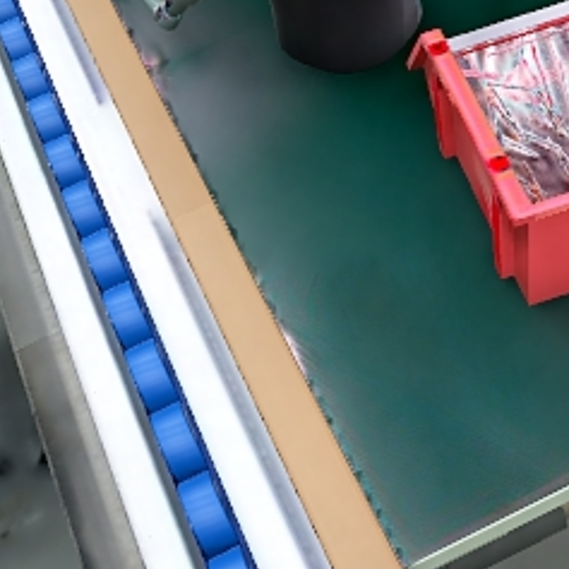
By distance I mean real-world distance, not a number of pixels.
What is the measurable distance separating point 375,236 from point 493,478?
13.7cm

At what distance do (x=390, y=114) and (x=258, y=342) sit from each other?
168 millimetres

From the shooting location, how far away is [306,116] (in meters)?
0.561

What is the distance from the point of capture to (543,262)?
0.444 meters

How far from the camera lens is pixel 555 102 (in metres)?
0.519

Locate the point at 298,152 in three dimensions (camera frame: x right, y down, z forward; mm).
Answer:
(8, -70, 548)

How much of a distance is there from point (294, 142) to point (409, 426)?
0.179m

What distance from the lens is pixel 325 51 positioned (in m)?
0.559

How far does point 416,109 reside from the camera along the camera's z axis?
1.801ft

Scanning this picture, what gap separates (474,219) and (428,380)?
0.090 metres

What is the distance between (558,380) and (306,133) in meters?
0.195

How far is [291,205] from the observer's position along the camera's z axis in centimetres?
52.9

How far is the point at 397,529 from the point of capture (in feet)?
1.390

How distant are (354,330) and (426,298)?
0.037m

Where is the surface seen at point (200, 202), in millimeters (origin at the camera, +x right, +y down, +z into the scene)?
(-40, -39, 499)

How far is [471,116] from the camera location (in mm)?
444

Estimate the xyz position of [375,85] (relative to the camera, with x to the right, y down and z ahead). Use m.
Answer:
(0.050, -0.109, 0.565)

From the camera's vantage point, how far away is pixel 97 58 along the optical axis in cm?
57.1

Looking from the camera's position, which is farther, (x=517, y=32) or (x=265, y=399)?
(x=517, y=32)
